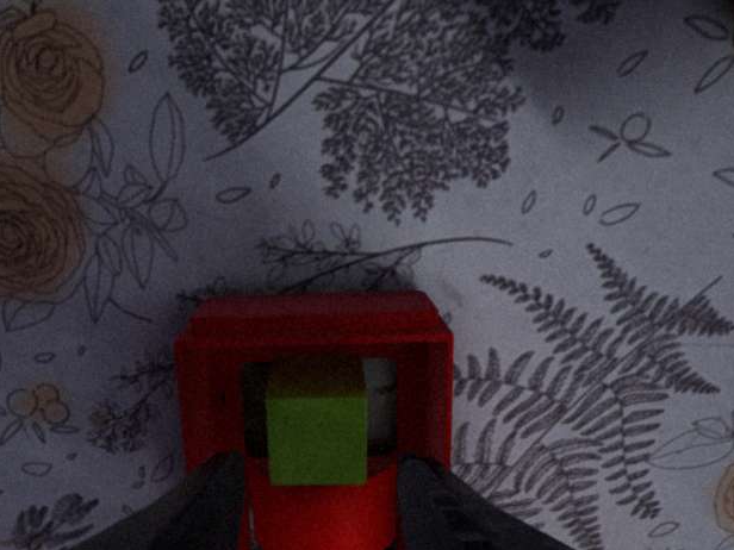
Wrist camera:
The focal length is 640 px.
Planning a pinch grasp: is the green block located at 319,443 narrower than the 4 cm finger gap?
[A] No [B] Yes
B
